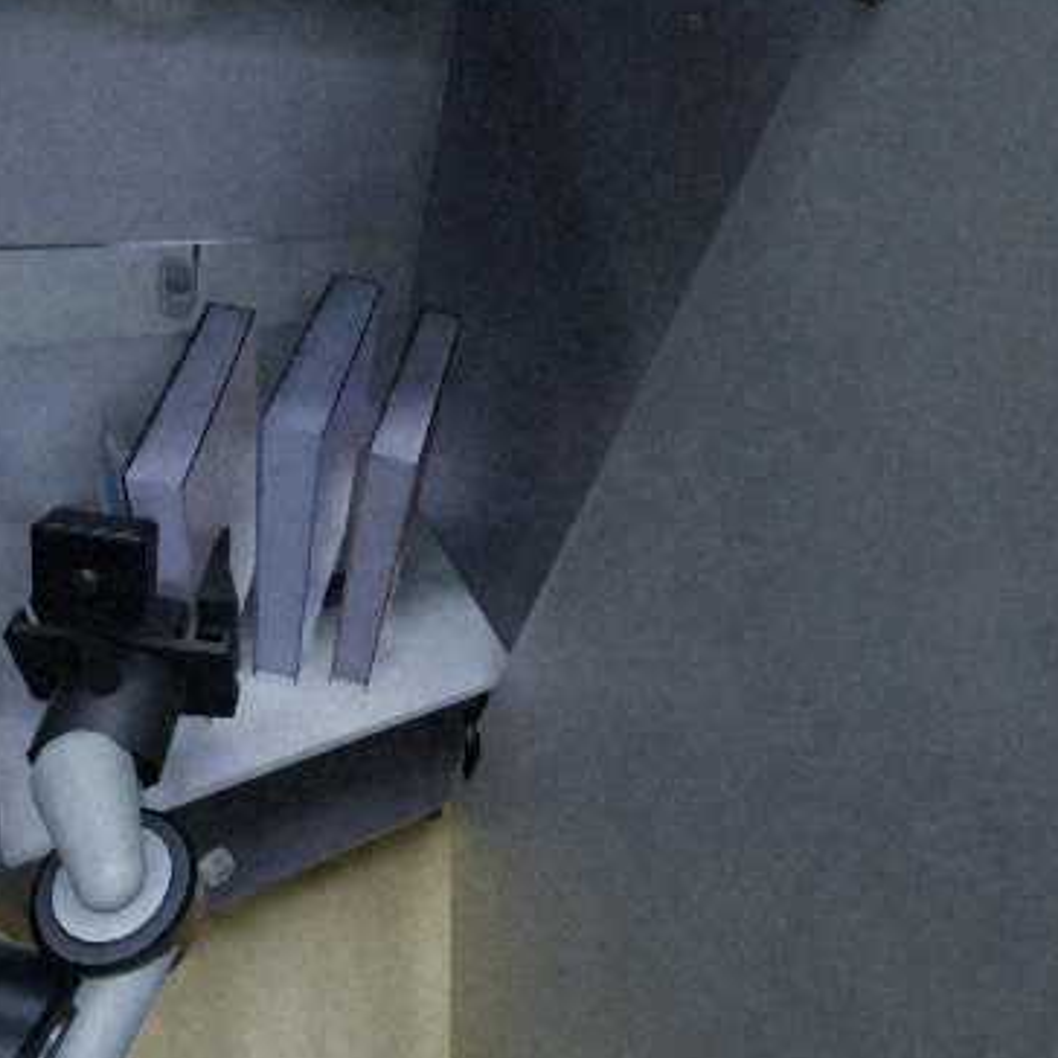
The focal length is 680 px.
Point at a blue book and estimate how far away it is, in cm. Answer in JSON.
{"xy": [303, 565], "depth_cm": 41.6}
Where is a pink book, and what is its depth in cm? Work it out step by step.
Position in the image: (361, 635)
Opposite edges: (340, 679), (433, 308)
Apparent size = sqrt((433 - 340)**2 + (679 - 308)**2) = 382 px
True size ~ 27.8 cm
Distance from the camera = focal length * true size / apparent size = 680 * 27.8 / 382 = 49.5 cm
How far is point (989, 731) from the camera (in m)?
0.138
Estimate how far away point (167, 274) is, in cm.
48.1
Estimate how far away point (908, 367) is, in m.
0.172
